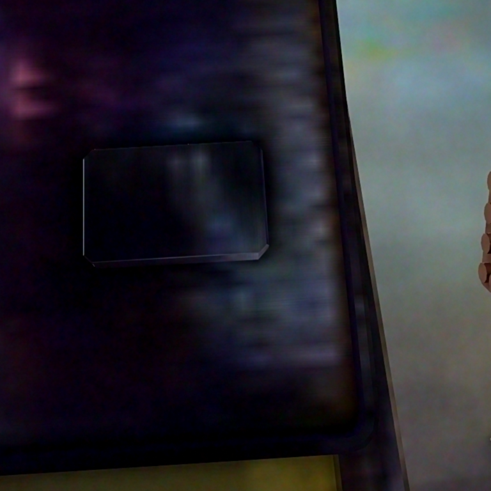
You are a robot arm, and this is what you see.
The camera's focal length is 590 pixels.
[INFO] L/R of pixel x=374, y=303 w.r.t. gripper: right
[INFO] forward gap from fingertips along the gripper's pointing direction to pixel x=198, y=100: 1.9 cm
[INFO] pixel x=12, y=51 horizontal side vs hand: left
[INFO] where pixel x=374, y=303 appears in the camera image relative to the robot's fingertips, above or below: below
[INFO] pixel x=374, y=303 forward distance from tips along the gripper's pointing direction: 4.8 cm
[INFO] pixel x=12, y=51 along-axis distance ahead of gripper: 2.6 cm
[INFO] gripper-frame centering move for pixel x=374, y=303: right 4.0 cm; down 4.2 cm
